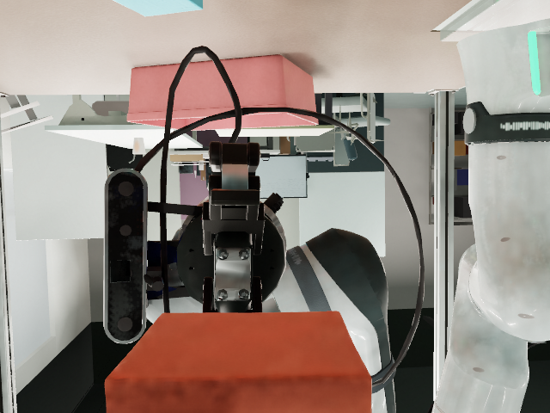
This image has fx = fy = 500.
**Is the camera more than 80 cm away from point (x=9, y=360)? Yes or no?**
yes

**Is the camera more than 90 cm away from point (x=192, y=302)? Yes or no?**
no

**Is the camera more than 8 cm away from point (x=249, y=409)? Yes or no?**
yes

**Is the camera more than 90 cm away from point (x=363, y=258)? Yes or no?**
no

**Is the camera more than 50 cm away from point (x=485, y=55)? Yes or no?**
yes

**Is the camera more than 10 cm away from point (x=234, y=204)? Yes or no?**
yes

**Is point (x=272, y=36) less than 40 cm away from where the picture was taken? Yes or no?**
no

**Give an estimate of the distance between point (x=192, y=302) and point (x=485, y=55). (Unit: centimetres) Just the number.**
48.8

